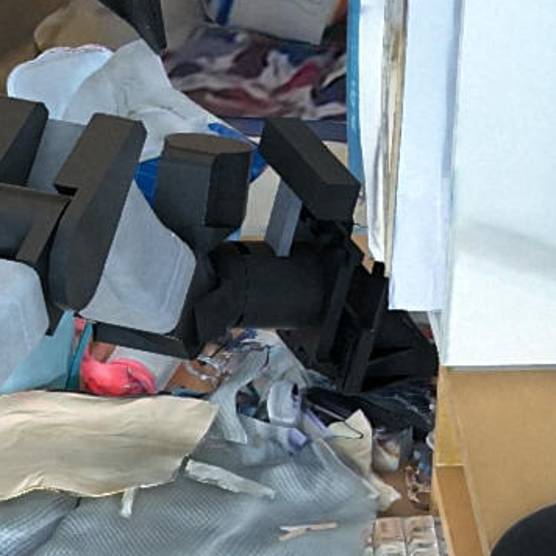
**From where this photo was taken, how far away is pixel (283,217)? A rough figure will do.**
2.5 meters.

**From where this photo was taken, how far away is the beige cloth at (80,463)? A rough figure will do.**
2.4 meters.

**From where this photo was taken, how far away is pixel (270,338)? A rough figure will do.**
2.6 meters.

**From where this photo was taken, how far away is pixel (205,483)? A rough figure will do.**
2.4 meters.

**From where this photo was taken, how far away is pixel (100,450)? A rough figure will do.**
2.4 meters.

